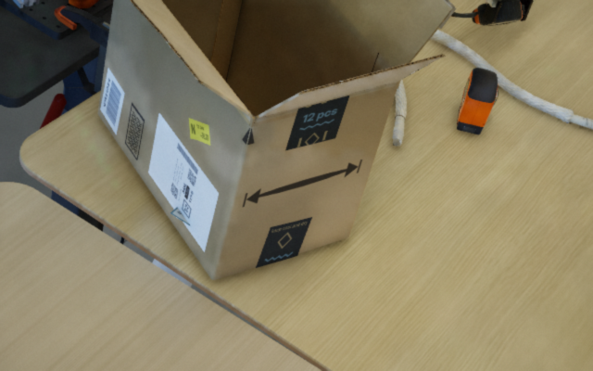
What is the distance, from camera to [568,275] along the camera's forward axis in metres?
1.759

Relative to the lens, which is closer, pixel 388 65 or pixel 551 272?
pixel 388 65

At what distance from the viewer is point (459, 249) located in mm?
1754

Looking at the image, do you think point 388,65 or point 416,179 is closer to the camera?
point 388,65

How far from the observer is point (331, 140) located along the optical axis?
5.094 ft

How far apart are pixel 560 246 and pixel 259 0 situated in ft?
1.713

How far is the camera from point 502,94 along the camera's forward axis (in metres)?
2.034

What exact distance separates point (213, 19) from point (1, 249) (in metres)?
0.442

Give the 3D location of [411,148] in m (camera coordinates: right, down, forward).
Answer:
(0.164, -0.052, 1.889)

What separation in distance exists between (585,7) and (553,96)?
0.287 meters

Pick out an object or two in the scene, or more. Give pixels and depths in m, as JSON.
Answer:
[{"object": "white rope", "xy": [547, 108], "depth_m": 2.012}]

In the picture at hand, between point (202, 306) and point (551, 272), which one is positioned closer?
point (202, 306)

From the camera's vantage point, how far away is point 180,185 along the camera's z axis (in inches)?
64.13

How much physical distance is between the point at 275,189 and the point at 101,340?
10.43 inches

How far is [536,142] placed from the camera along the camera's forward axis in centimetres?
196.1

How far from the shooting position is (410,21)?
5.098 ft

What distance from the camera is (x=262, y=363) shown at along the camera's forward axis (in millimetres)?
1539

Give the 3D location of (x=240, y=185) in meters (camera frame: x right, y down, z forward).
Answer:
(-0.064, -0.001, 1.511)
